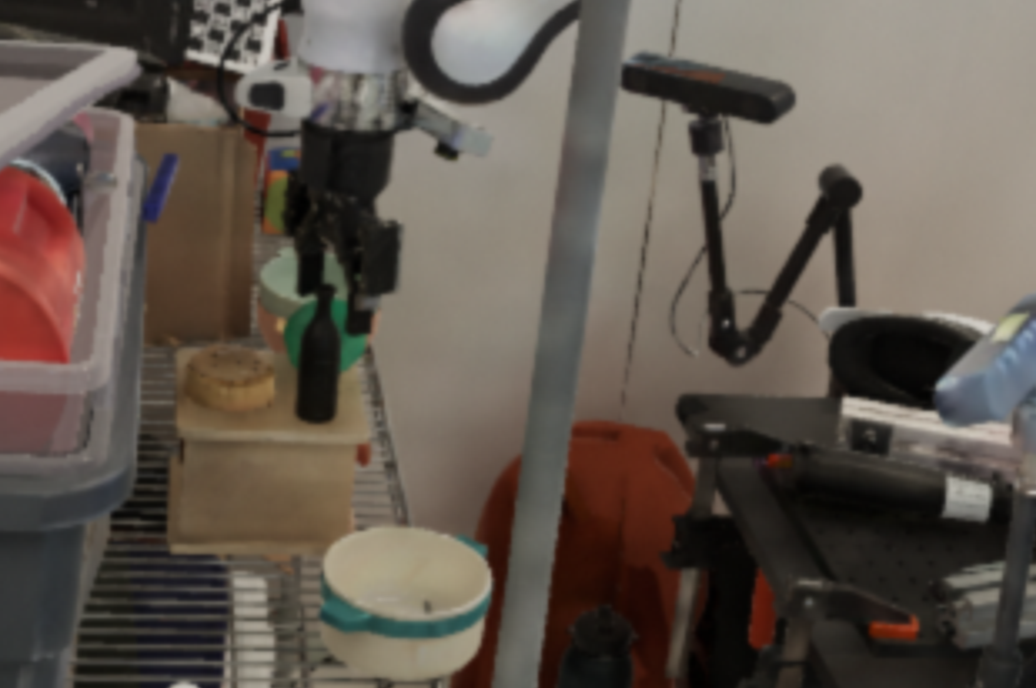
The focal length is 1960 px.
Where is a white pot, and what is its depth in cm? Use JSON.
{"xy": [379, 576], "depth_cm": 149.2}
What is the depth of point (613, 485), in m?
2.436
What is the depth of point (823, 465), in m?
1.617
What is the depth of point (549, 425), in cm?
101.5
